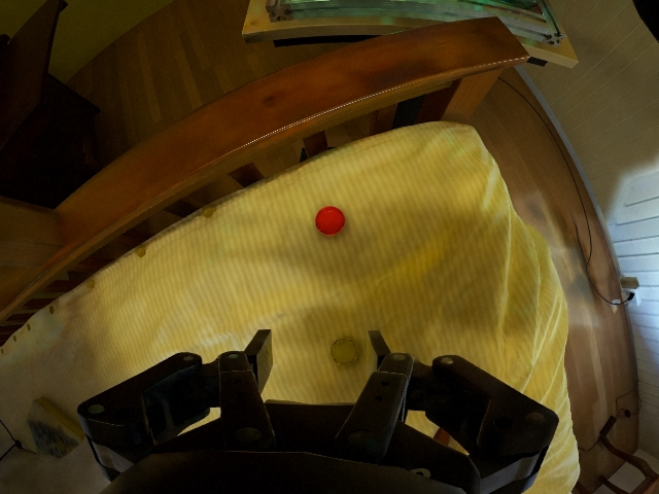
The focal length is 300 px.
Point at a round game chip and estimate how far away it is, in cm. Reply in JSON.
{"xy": [327, 219], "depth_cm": 32.4}
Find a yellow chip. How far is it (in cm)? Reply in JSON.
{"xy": [349, 353], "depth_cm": 33.2}
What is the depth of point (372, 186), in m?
0.334
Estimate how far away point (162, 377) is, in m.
0.087
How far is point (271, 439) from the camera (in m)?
0.057
